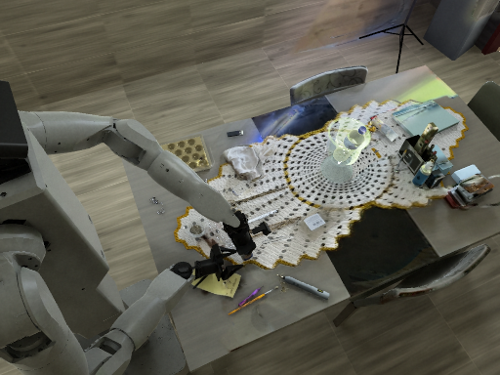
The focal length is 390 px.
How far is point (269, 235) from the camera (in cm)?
155.8
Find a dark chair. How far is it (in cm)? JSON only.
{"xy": [446, 268], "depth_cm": 160.4}
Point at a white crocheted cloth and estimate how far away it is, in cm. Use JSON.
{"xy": [276, 247], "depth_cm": 153.2}
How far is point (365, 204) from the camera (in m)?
1.648
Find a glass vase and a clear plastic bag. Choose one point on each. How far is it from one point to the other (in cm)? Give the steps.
Glass vase: pixel (338, 130), depth ≈ 159.7 cm
Clear plastic bag: pixel (320, 218), depth ≈ 160.2 cm
Difference in the image plane ≈ 37.1 cm
Depth difference = 160.2 − 159.7 = 0.5 cm
Straight-line distance = √(difference in the image plane² + depth difference²) = √(37.1² + 0.5²) = 37.1 cm
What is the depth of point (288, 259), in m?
1.507
